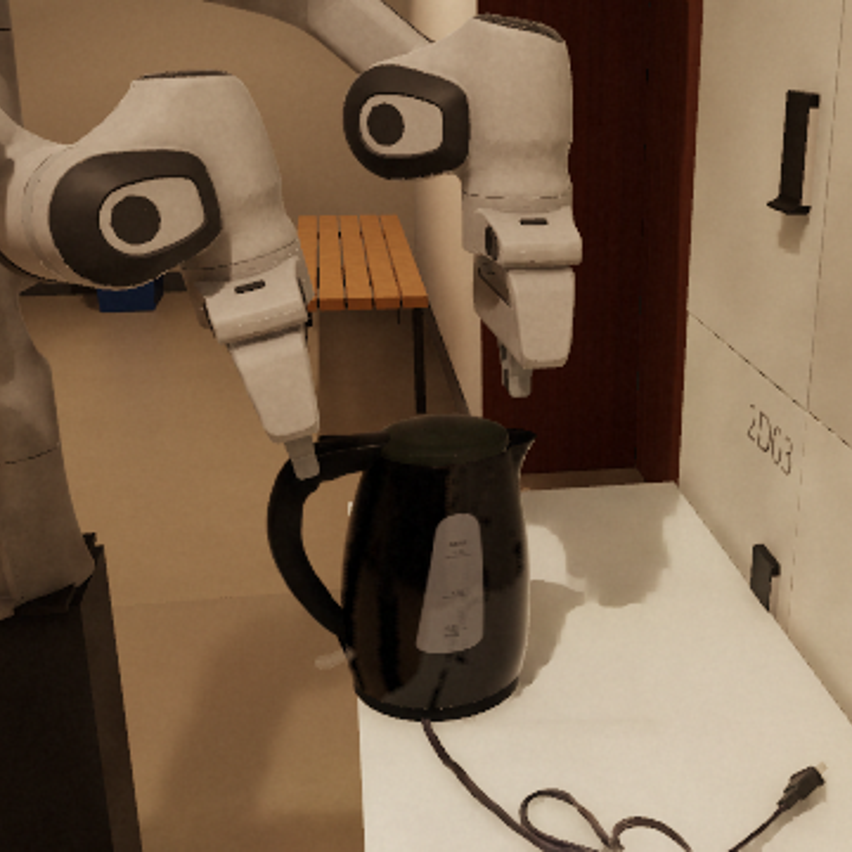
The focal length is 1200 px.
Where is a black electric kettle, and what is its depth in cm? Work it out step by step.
Pixel: (429, 566)
Opposite edges: (393, 704), (404, 419)
Apparent size = sqrt((404 - 393)**2 + (704 - 419)**2) = 285 px
Real size ~ 23.1 cm
Depth = focal length * real size / apparent size = 1200 * 23.1 / 285 = 97.3 cm
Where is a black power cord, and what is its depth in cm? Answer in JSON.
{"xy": [472, 786], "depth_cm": 88.4}
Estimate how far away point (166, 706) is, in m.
2.367
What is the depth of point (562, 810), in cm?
87.5
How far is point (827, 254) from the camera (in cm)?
101.6
